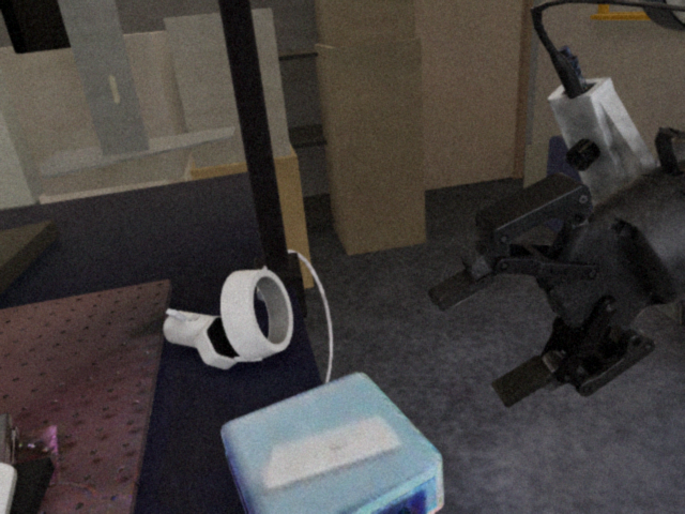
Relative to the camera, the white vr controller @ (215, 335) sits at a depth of 50 cm.
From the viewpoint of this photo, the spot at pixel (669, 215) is 28 cm away.
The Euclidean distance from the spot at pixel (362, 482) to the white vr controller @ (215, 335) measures 23 cm.
